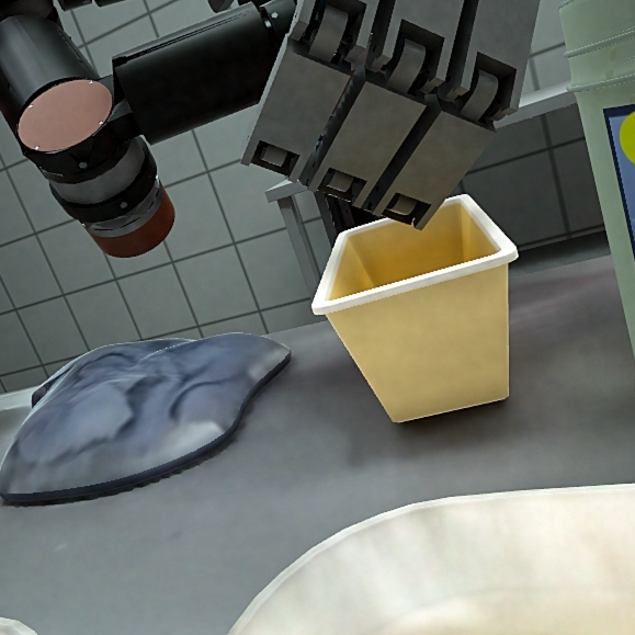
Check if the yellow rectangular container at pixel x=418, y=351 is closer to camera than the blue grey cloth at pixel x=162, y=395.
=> yes
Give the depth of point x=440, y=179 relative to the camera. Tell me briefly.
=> Maybe 10.3 in.
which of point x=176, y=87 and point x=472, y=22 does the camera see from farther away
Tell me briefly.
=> Farther: point x=176, y=87
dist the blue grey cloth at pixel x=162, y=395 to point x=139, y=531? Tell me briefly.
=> Close to 3.1 in.
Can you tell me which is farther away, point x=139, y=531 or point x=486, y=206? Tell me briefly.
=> My answer is point x=486, y=206.
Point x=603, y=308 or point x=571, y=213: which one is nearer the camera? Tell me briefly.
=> Point x=603, y=308, it seems.
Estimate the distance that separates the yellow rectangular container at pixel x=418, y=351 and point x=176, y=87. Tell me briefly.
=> It comes to 13.7 in.
